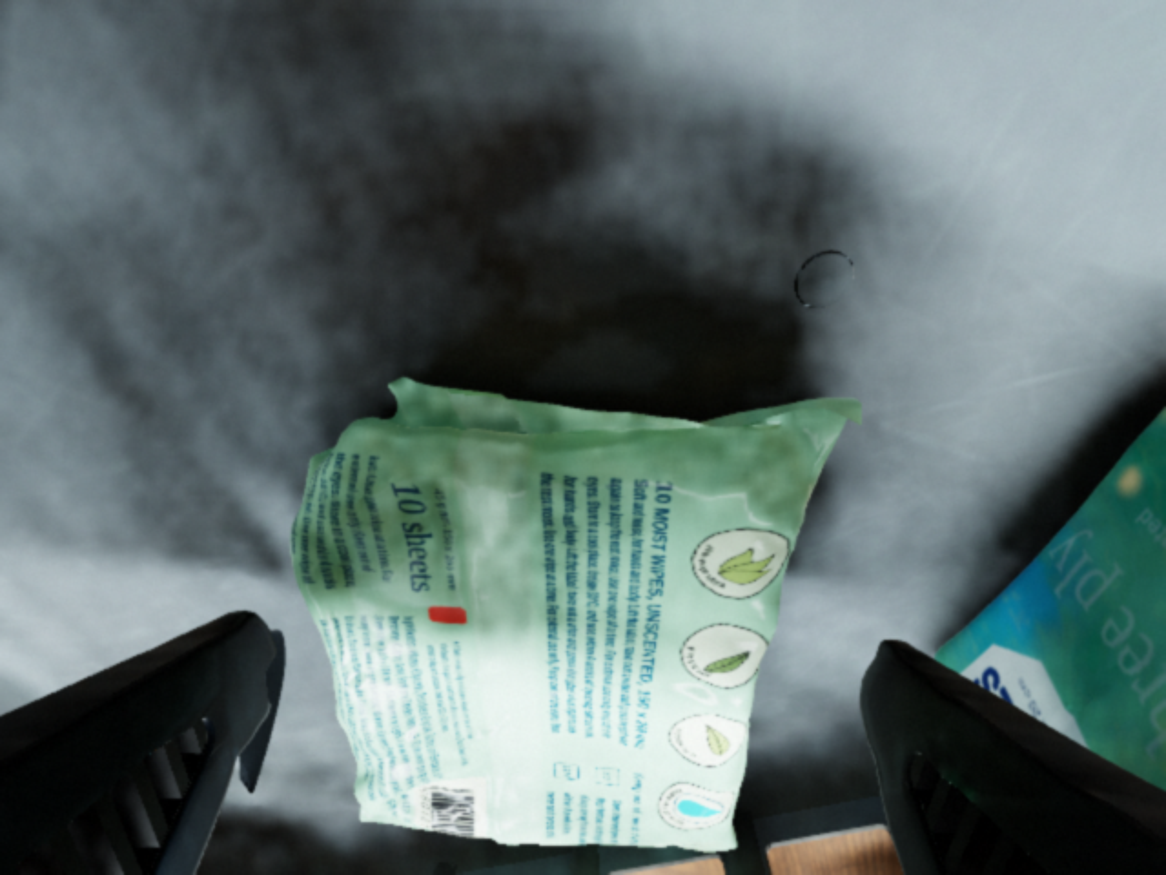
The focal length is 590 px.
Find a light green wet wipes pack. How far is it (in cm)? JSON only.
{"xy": [498, 542], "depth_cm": 8.1}
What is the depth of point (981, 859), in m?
0.070
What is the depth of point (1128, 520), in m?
0.089
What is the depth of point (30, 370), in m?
0.085
